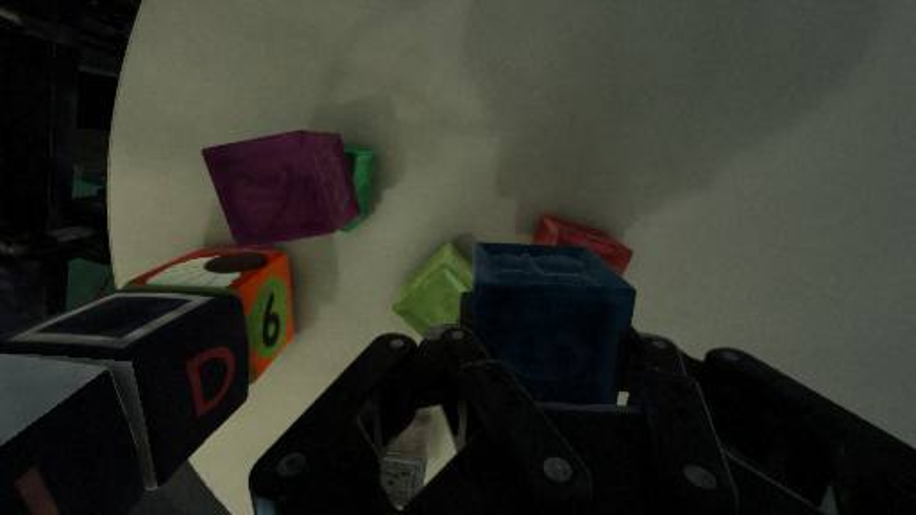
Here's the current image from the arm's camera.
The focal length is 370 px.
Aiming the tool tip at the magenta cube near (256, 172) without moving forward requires 5.5 in to the left and 2.3 in up.
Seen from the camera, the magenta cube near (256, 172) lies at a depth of 7.7 in.
